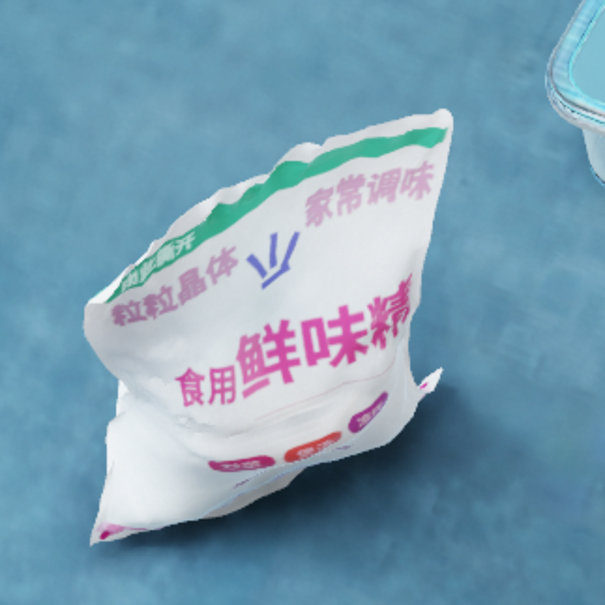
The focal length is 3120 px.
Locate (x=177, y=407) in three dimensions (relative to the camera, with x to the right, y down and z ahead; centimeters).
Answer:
(-3.5, 2.9, 87.6)

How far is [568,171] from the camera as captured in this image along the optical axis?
3.373 ft

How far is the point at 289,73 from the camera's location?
3.427 ft

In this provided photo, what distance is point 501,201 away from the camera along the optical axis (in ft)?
3.35

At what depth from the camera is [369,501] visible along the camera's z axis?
96.1 cm

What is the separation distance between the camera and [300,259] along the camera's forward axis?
2.859ft

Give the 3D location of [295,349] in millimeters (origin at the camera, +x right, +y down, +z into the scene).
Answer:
(-2, 13, 883)

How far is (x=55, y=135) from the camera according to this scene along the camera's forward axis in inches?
40.46

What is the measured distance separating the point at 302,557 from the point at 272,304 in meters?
0.11

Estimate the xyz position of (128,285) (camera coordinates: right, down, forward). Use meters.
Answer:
(-0.046, -0.004, 0.829)

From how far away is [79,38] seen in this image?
104.9 cm

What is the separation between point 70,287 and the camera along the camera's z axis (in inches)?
39.26

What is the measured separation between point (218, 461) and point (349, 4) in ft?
0.74

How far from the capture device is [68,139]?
1027 mm
